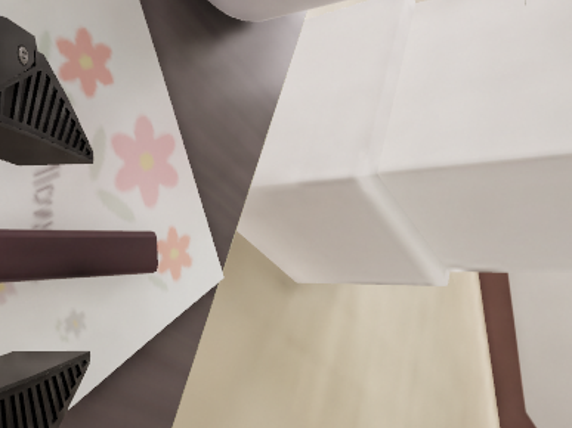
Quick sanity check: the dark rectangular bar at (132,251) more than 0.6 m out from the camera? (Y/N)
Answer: N
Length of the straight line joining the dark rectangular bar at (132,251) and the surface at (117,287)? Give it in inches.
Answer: 0.9 in
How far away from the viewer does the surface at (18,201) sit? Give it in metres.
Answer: 0.237 m
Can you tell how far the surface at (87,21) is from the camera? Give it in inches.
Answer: 10.6 in
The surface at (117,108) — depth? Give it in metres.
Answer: 0.281 m
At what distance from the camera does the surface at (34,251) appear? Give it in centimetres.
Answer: 22.6 cm
